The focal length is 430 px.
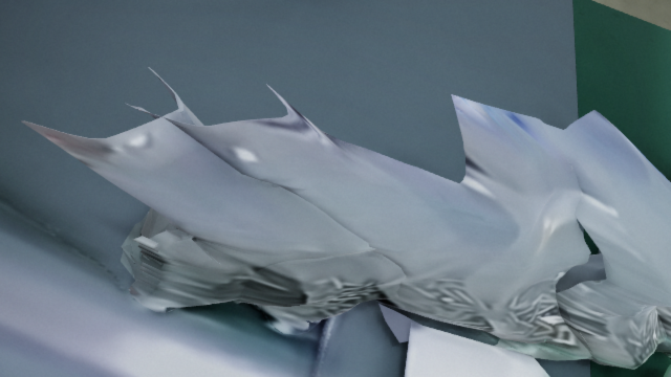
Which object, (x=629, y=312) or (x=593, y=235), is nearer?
(x=593, y=235)

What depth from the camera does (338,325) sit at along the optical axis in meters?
0.504

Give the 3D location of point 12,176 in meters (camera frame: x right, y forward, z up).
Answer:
(-0.377, 0.497, 0.014)

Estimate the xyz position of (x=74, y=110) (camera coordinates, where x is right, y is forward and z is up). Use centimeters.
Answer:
(-33.6, 55.0, 10.1)

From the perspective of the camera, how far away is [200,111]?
0.591 m

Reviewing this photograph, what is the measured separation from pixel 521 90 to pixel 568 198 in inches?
15.58

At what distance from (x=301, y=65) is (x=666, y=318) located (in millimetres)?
602

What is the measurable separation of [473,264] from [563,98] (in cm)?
49.2

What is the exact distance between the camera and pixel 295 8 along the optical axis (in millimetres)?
718

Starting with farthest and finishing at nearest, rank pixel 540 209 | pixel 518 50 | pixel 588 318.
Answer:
pixel 518 50
pixel 588 318
pixel 540 209

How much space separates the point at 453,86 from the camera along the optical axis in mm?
720

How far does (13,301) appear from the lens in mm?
442

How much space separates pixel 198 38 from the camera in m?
0.646

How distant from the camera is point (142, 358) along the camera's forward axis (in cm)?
44.5

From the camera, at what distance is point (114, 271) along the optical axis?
1.562 ft

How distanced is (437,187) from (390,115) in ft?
1.005

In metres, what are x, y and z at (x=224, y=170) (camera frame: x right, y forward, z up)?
(-0.092, 0.355, 0.015)

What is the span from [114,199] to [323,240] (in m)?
0.283

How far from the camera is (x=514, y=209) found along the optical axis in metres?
0.387

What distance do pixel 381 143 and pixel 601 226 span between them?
30.7 cm

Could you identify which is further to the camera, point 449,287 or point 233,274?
point 449,287

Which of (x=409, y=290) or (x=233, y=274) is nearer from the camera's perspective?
(x=233, y=274)

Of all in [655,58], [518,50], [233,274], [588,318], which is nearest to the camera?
[233,274]
